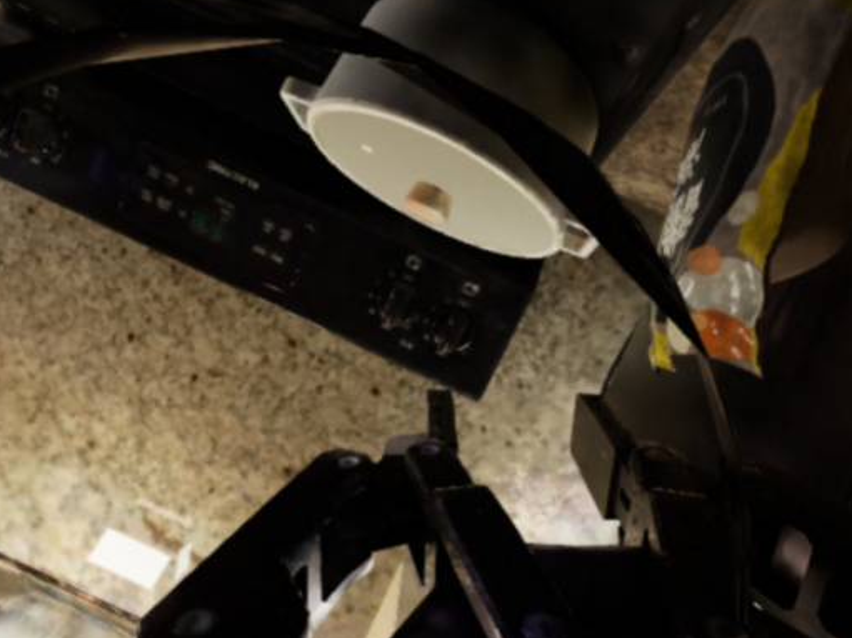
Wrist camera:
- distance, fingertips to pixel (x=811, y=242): 18.3 centimetres
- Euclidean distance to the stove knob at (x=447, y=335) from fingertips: 44.3 centimetres
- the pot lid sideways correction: 0.9 centimetres left
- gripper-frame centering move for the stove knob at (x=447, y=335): 0.2 centimetres left; 10.4 centimetres down
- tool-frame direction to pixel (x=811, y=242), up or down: up
